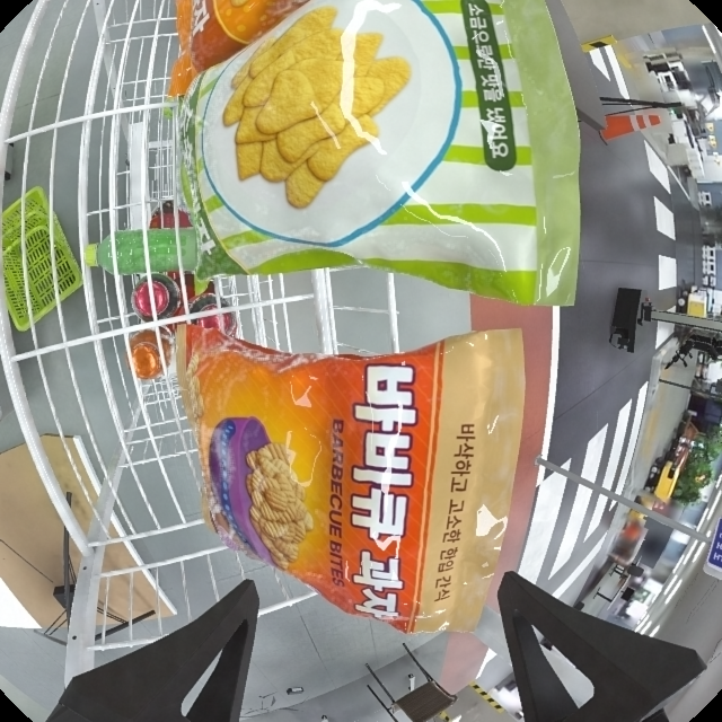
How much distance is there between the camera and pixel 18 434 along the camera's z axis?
723 mm

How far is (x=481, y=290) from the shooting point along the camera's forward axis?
0.108 metres

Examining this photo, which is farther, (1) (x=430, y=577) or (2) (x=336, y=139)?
(1) (x=430, y=577)

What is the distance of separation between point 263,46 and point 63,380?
1.198m

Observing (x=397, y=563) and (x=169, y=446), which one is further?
(x=169, y=446)

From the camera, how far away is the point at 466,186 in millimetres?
95

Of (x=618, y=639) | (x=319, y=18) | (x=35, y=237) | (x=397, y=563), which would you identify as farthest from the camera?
(x=35, y=237)

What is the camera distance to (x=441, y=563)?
132mm

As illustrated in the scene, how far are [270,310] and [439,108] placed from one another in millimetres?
1096

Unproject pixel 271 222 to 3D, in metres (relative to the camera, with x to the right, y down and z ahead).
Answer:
(-0.037, -0.057, 0.128)

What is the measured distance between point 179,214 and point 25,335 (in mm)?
819

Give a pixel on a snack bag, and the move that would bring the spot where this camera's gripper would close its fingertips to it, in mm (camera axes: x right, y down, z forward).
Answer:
(414,464), offset (15, -41, 30)

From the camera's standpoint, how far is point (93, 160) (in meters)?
0.713

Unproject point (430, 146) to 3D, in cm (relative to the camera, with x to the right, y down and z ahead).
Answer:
(2.3, -7.0, 9.3)

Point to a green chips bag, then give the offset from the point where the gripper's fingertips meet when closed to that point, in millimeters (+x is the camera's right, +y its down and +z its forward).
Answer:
(398, 144), offset (6, -153, -4)

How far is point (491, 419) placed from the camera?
12.5 centimetres

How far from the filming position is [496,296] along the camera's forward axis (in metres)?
0.106

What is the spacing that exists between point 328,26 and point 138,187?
70.4cm

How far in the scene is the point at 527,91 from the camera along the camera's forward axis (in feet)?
0.253

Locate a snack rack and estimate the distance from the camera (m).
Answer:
(325,315), 0.250 m
